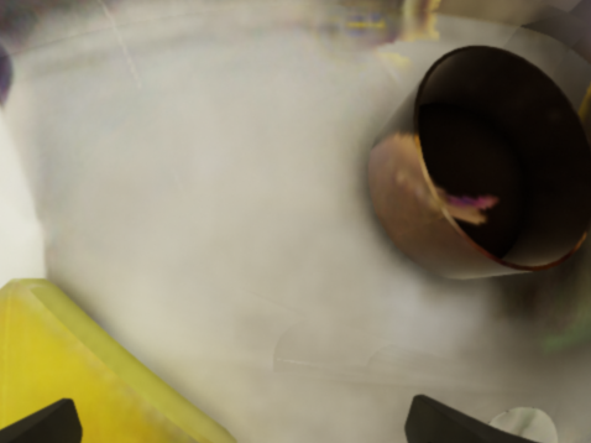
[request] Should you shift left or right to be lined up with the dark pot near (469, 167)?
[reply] Right
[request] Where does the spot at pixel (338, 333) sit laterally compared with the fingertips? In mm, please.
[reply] Right 36mm
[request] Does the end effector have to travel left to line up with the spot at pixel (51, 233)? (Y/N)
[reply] Y
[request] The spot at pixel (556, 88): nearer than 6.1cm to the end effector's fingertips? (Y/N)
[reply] N
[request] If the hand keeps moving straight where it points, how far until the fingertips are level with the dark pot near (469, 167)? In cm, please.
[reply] Approx. 6.1cm
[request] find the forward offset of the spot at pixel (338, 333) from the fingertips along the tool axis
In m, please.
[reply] Approx. 0.042m
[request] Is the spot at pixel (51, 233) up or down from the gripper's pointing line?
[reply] Up
